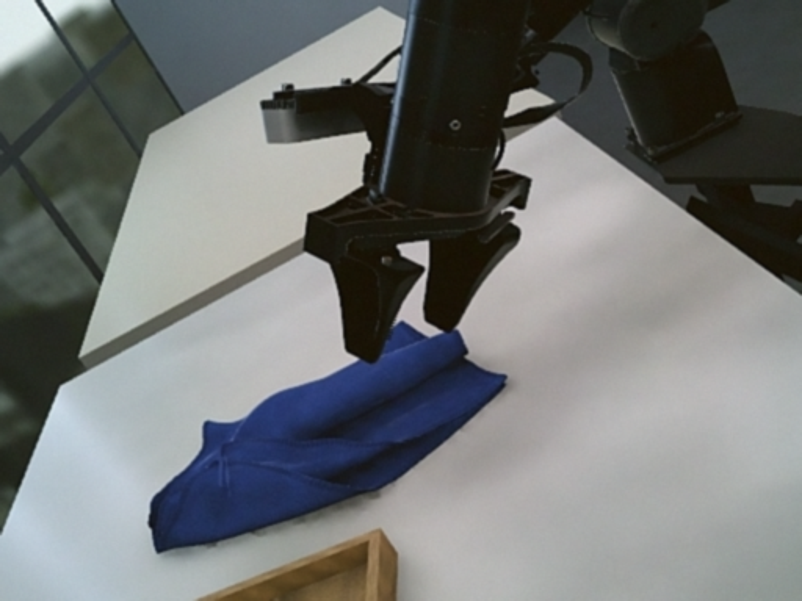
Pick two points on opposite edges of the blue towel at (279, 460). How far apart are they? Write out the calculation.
Real size ~ 29.6 cm
Edges: (150, 527), (473, 362)
Apparent size = sqrt((473 - 150)**2 + (527 - 362)**2) = 363 px
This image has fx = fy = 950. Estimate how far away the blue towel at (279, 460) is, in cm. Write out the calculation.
Depth = focal length * real size / apparent size = 950 * 29.6 / 363 = 77.5 cm
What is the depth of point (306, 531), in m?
0.710
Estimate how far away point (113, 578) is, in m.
0.785
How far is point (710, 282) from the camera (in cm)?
72.9
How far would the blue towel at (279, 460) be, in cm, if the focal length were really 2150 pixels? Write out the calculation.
Depth = focal length * real size / apparent size = 2150 * 29.6 / 363 = 175.3 cm
